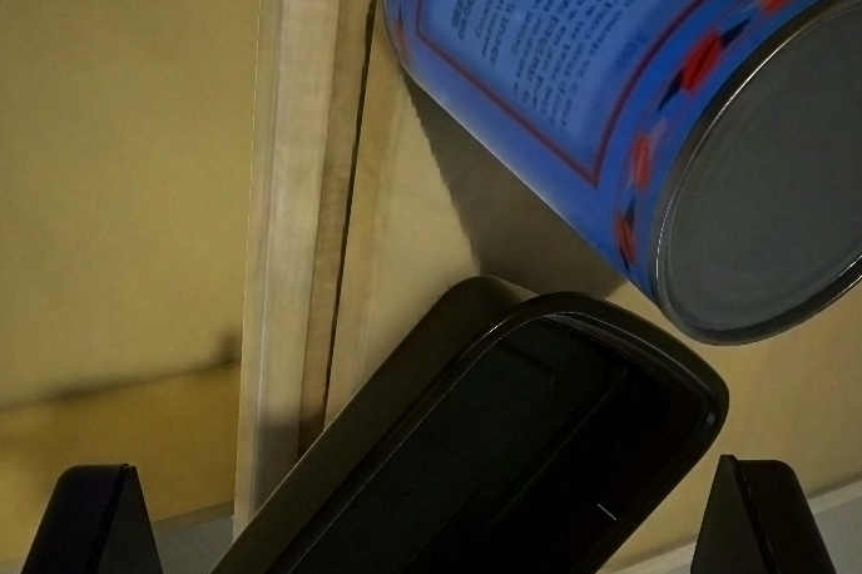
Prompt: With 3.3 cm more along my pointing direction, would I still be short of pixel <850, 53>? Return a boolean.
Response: true

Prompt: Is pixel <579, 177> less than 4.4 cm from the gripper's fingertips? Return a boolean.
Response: false

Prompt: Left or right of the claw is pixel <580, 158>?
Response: right

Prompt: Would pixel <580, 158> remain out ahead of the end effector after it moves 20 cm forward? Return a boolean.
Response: false

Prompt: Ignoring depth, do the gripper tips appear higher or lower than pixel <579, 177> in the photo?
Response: lower

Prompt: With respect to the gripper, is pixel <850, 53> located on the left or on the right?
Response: right

